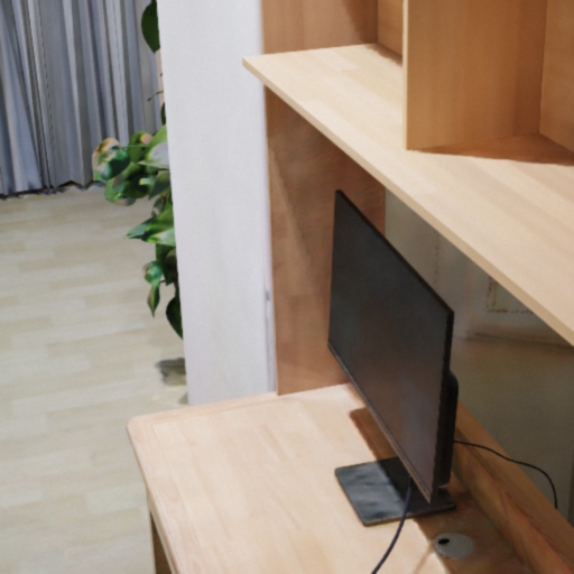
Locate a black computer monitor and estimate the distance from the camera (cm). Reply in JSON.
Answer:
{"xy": [412, 322], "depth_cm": 170.2}

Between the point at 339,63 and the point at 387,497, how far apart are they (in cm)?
73.7

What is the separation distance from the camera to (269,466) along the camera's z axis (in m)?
2.072

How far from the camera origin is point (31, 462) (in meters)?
3.458

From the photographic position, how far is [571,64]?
1443 millimetres

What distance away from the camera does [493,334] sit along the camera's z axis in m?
2.484

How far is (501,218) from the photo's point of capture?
1.273 metres

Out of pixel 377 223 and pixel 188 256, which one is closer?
pixel 377 223

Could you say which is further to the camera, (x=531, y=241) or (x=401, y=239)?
(x=401, y=239)

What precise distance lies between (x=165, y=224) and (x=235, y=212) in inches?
37.49

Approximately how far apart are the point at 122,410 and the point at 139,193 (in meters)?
0.707

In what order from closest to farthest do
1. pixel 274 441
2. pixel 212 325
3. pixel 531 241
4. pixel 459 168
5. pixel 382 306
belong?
pixel 531 241
pixel 459 168
pixel 382 306
pixel 274 441
pixel 212 325

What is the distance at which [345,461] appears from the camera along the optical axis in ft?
6.827

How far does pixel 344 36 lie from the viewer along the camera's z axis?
204.8 centimetres

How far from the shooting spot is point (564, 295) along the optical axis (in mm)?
1087

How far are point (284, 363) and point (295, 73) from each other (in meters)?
0.633

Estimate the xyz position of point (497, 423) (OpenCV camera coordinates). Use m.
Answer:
(0.470, 0.304, 2.582)

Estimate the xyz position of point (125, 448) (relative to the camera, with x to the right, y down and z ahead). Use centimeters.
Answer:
(-49.2, 49.2, 350.9)
